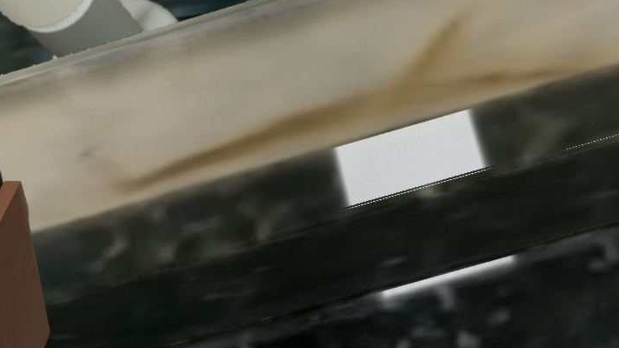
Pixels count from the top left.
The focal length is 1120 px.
How far back from the lens is the spot at pixel <571, 114> (millimetres)?
270
How far back from the lens is the spot at pixel <396, 144> (millimetres)?
278
How far back from the lens is the spot at pixel <262, 210> (millimetres)?
281
How far back from the lens is the spot at pixel <426, 157> (millimetres)?
275
How far back from the lens is the spot at pixel <514, 189> (millimetres)?
285
How far back from the lens is the spot at pixel <588, 152> (millimetres)?
271
how far is it the spot at pixel <262, 210> to the spot at pixel <588, 152>
I need it in millimetres.
82
Quick check: how far is the spot at pixel <571, 114> from the spot at pixel <514, 189> (millimetres)?
27
